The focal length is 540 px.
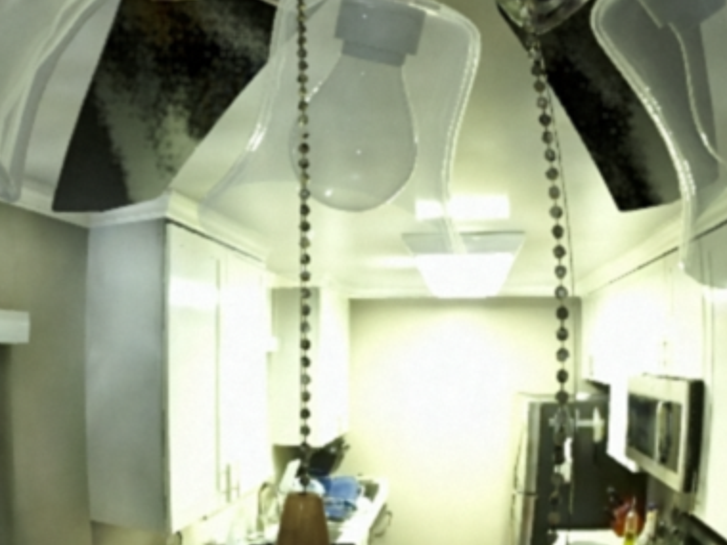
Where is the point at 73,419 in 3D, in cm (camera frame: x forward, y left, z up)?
(147.4, 91.1, -45.3)

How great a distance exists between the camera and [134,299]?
155.7 centimetres

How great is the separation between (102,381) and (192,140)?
1.31 m

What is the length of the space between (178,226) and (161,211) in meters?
0.10

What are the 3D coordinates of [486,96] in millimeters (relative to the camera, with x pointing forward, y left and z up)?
(1012, -248, 348)

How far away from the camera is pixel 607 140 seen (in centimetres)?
48.3

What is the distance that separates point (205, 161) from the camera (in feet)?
4.36

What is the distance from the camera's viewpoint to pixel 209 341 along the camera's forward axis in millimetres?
1801

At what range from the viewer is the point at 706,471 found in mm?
1512

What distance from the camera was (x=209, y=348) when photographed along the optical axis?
1.80 m

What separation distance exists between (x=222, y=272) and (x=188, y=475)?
29.23 inches

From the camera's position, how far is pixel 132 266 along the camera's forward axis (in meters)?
1.57

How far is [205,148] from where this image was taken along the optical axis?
1240 millimetres

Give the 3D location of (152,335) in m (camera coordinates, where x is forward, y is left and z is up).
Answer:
(1.527, 0.637, -0.184)

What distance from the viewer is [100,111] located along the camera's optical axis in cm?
39.2

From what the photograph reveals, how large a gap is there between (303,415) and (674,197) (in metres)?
0.69

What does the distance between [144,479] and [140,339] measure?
1.444ft
